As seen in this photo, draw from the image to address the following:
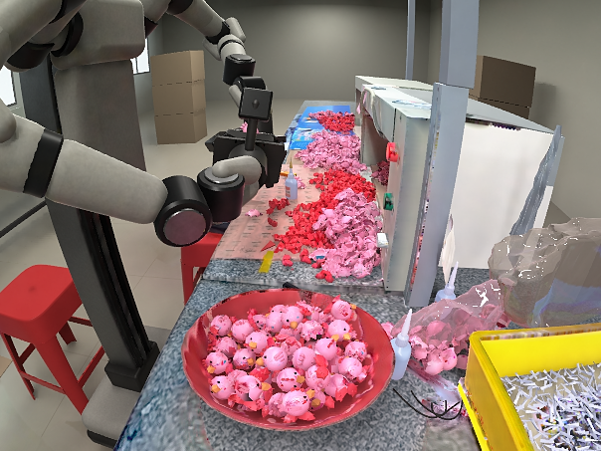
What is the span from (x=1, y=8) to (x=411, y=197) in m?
0.568

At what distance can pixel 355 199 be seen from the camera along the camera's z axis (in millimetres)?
789

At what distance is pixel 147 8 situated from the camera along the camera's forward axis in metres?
0.592

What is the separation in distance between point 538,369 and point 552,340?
0.173 feet

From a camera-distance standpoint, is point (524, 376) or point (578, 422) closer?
point (578, 422)

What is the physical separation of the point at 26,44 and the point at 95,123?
0.197 m

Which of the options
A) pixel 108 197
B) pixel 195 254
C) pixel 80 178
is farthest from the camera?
pixel 195 254

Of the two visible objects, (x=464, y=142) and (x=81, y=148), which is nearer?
(x=81, y=148)

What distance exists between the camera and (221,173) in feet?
1.264

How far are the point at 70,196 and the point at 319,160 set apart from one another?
36.26 inches

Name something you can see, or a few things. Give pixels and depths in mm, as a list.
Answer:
- yellow crate (494,406): 284 mm
- red stool (33,317): 794 mm

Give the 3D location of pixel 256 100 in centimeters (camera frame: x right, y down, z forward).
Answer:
(-5.7, -16.6, 43.4)

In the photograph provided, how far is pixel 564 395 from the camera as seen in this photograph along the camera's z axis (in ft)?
1.066

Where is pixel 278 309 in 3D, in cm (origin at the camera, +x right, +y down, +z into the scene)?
(-3.1, 11.7, 47.5)

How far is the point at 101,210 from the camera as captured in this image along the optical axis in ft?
0.973

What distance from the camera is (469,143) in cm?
51.4

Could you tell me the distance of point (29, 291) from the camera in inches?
35.71

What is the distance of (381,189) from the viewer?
0.936 metres
